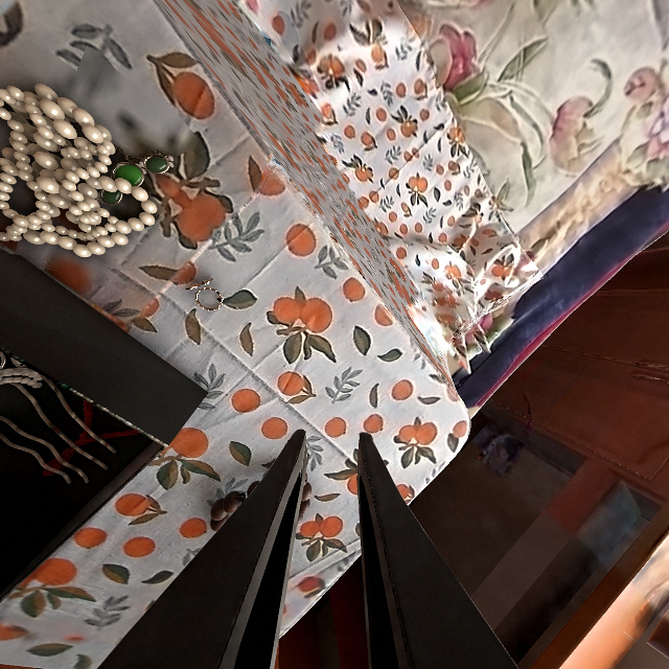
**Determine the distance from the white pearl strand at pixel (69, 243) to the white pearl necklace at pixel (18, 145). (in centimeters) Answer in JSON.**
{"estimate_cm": 4.6}

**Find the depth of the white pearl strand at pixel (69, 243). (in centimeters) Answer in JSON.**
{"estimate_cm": 11.8}

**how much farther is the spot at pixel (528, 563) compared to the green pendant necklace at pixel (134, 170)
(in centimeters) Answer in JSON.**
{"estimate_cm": 56.9}

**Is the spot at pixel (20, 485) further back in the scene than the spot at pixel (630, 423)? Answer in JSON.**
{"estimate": false}

